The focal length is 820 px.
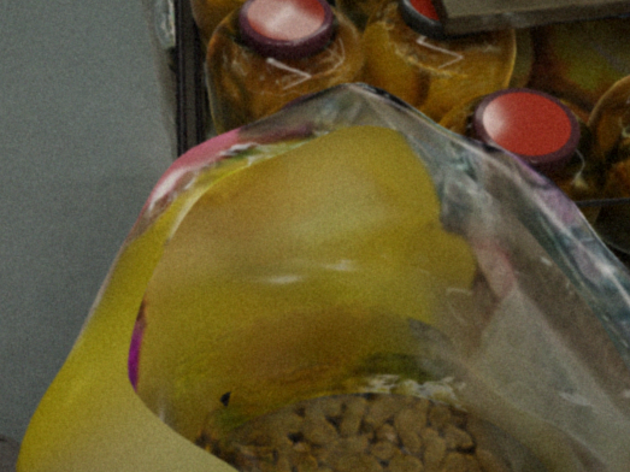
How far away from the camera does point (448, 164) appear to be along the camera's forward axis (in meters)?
0.301

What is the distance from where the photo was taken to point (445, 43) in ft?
2.046

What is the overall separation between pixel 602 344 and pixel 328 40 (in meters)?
0.379

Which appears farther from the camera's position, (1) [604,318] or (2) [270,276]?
(2) [270,276]

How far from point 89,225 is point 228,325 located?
3.869ft

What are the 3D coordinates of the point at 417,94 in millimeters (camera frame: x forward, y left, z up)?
(638, -81, 111)

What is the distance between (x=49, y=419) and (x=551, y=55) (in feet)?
2.166

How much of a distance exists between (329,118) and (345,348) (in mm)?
202

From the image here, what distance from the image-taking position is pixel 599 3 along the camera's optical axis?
1.986ft

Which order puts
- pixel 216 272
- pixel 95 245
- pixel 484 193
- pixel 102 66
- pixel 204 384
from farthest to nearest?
pixel 102 66
pixel 95 245
pixel 204 384
pixel 216 272
pixel 484 193

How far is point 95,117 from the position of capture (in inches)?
66.26

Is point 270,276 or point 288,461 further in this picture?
point 288,461

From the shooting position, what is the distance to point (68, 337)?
1.382 metres

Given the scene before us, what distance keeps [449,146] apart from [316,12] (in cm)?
36.3

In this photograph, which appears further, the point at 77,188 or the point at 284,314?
the point at 77,188

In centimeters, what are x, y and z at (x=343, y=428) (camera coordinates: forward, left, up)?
(49.5, -1.7, -11.5)

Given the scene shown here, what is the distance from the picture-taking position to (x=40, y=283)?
1444 millimetres

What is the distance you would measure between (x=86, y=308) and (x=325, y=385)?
1005mm

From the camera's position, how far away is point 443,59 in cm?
62.2

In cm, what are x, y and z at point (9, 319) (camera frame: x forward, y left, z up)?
(140.1, 52.5, -14.3)

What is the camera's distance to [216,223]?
334 mm

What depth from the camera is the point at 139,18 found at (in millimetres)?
1870

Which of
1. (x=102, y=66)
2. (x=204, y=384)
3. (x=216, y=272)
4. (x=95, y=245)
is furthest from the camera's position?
(x=102, y=66)
